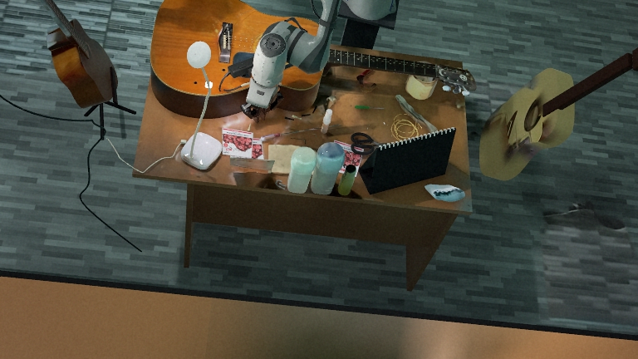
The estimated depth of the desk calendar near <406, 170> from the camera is 2.42 m.
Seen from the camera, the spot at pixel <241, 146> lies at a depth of 2.45 m.
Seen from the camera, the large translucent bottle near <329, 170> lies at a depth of 2.28 m.
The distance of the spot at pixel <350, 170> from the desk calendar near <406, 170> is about 0.19 m.
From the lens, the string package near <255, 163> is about 2.31 m away.
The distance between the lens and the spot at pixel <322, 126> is 2.50 m.
